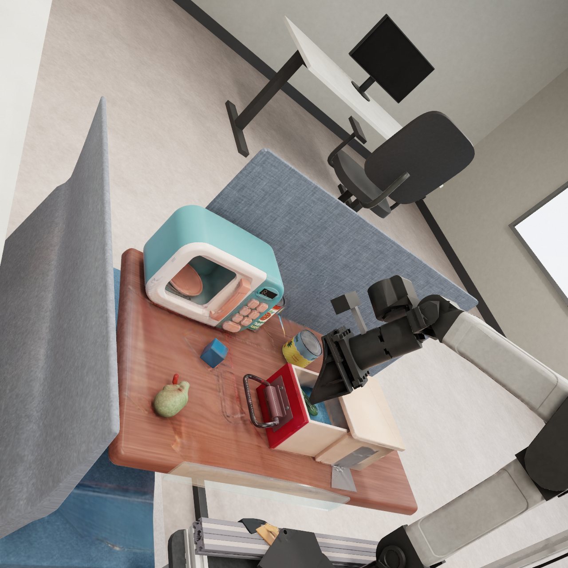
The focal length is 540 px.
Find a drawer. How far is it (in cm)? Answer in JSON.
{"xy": [292, 432], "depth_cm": 87.3}
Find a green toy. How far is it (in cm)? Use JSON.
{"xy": [176, 394], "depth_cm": 76.4}
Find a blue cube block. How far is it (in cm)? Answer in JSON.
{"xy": [218, 353], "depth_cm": 90.2}
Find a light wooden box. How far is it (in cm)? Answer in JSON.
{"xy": [364, 441], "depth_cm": 92.0}
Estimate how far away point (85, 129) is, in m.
2.42
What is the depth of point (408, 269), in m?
1.18
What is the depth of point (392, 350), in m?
0.85
